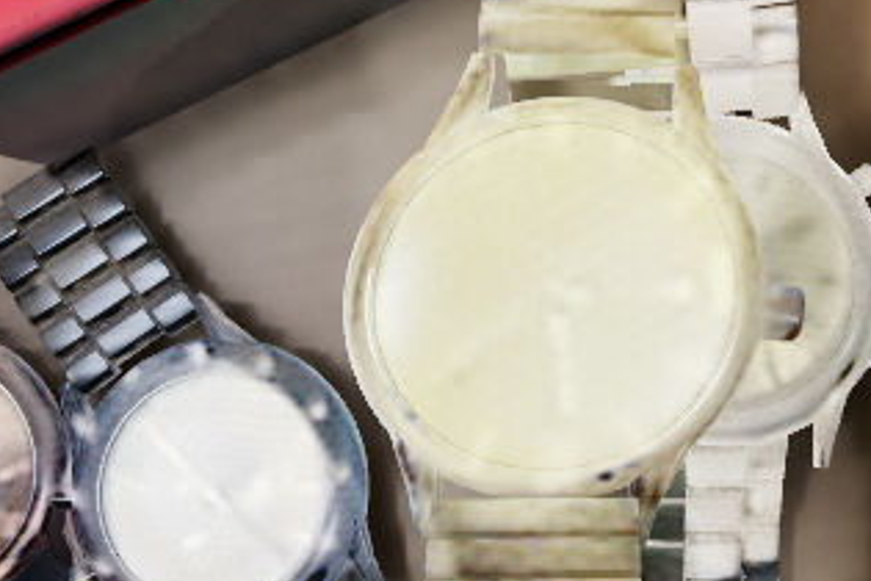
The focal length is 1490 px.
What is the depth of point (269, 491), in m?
0.198
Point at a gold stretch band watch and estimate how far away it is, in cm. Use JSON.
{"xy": [598, 369], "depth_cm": 12.4}
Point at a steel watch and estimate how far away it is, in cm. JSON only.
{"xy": [239, 538], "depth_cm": 19.7}
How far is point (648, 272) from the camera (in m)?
0.124
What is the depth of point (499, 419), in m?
0.123
